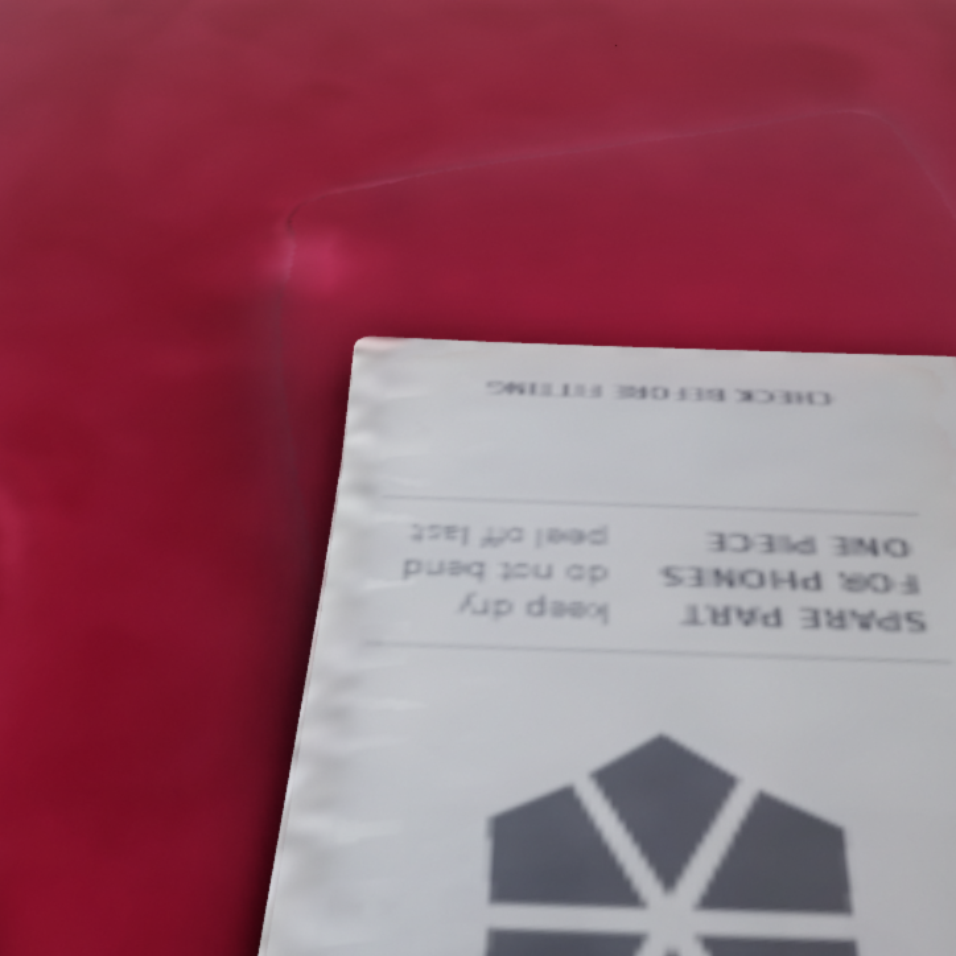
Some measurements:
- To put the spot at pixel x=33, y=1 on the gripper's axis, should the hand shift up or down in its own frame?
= up
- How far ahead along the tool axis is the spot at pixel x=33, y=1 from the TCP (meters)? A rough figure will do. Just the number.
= 0.16
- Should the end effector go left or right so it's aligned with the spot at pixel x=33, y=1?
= left
